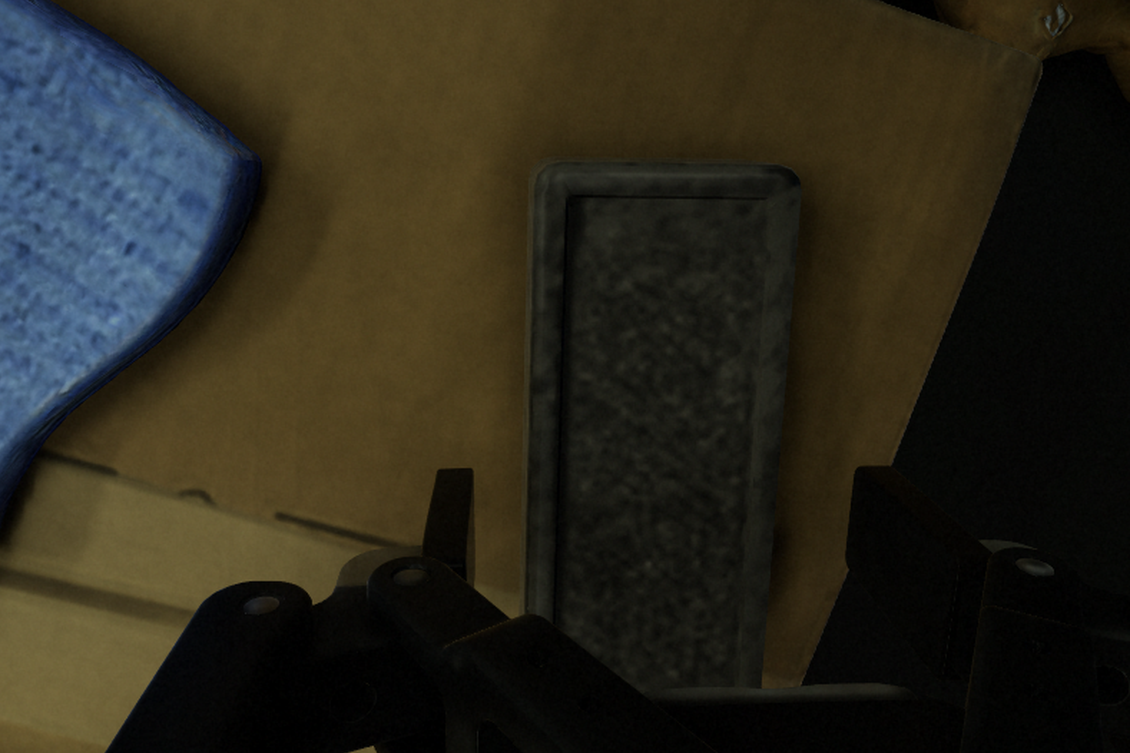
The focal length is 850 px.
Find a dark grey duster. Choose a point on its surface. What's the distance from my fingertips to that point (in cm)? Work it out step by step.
Where the fingertips would meet: at (657, 496), depth ≈ 17.3 cm
Dark grey duster: at (691, 358), depth ≈ 16.4 cm
Ahead = object depth − fingertip depth = 16.4 − 17.3 = -0.9 cm
Right of the fingertips ≈ 0.6 cm
Down from the fingertips ≈ -2.8 cm
Distance = √(ahead² + right² + down²) = √((-0.9)² + 0.6² + (-2.8)²) = 3.0 cm
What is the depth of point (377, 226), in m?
0.185
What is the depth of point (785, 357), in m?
0.165
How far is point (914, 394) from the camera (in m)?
0.197
